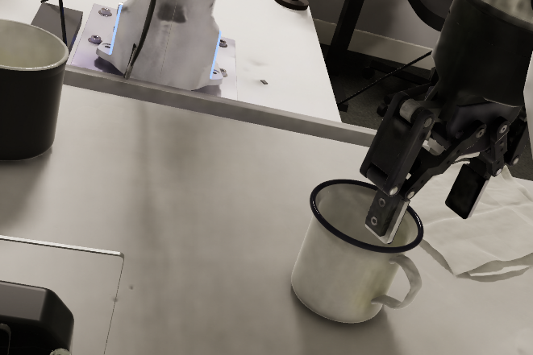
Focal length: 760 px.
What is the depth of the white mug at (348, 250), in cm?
60.0
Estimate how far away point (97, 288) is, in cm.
55.0
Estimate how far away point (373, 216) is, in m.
0.493
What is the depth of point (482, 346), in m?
0.638
